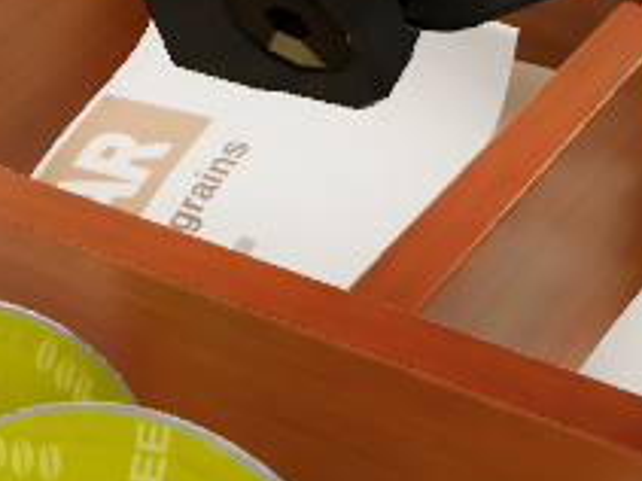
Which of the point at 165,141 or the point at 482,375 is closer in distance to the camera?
the point at 482,375

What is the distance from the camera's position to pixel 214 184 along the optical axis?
0.630ft

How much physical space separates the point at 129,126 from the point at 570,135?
0.05 m

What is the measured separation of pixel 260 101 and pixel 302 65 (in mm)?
116

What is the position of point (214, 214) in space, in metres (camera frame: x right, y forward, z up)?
(-0.011, 0.189, 0.003)

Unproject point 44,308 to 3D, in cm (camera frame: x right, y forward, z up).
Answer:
(-2.5, 16.5, -0.6)

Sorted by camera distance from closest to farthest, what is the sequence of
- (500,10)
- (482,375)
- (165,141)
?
(500,10) → (482,375) → (165,141)

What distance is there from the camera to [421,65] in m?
0.20

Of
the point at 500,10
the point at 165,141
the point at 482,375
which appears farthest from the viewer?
the point at 165,141

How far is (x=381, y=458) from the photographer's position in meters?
0.15

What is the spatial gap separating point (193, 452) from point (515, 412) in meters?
0.03

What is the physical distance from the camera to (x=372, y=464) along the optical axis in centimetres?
15.2

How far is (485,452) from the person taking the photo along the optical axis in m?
0.14

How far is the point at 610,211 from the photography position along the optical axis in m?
0.19

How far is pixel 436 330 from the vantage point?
0.15 metres

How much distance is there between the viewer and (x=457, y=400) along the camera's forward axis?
0.470 ft

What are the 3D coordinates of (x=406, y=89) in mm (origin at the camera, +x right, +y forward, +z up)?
(9, 195, 16)

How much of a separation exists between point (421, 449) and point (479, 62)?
0.06m

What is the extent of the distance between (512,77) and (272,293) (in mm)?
55

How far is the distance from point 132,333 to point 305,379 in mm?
18

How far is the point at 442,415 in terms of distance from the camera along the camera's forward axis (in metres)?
0.14
